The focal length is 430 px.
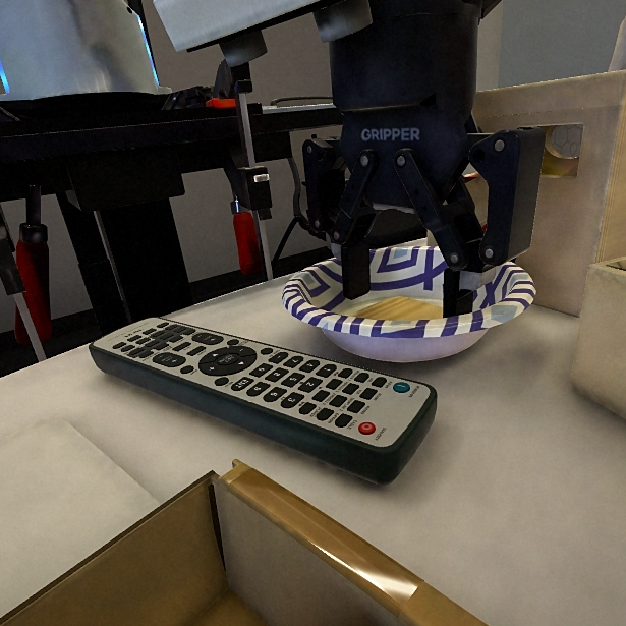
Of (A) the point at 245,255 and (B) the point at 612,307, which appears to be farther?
(A) the point at 245,255

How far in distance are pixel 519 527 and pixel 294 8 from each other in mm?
186

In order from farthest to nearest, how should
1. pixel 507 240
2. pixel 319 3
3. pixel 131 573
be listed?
pixel 507 240
pixel 319 3
pixel 131 573

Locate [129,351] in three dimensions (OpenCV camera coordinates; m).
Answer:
(-0.104, 0.022, 0.246)

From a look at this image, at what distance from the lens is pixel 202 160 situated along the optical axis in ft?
1.505

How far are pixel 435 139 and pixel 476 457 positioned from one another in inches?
5.76

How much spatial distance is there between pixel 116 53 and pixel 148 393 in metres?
0.376

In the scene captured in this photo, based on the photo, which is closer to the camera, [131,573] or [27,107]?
[131,573]

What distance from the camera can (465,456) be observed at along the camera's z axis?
6.84 inches

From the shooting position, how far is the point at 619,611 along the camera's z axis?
115mm

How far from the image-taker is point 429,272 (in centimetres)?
32.0

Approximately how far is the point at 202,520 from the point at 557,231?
26.4cm

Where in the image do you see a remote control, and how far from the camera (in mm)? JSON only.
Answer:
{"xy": [253, 380], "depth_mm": 202}

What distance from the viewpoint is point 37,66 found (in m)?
0.411

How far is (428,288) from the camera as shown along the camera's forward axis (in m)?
0.320

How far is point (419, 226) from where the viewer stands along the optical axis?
5.860 feet

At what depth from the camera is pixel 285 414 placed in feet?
0.578

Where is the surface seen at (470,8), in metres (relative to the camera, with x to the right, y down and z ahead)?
(0.069, -0.133, 0.188)
